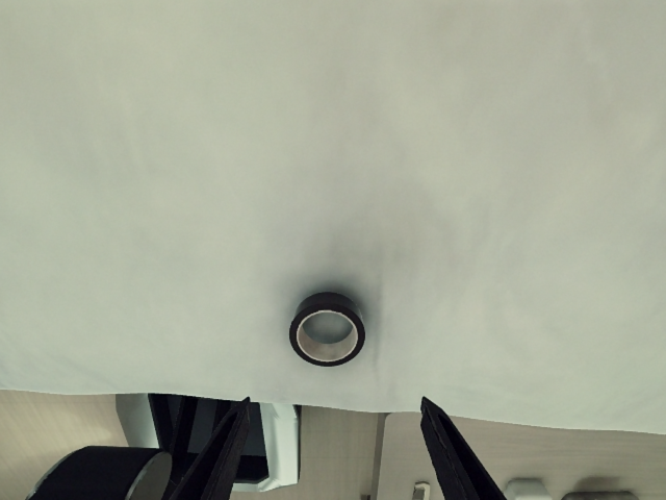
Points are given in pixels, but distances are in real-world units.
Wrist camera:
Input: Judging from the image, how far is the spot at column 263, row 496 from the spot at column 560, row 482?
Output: 1.501 meters.
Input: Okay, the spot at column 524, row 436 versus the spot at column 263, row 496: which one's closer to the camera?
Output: The spot at column 524, row 436.
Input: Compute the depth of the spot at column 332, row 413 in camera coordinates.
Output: 0.956 meters.
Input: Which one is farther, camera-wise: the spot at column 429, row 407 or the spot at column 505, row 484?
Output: The spot at column 505, row 484.
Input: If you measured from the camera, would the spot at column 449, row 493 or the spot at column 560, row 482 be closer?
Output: The spot at column 449, row 493.
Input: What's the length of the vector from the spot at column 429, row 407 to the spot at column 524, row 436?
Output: 0.348 meters.
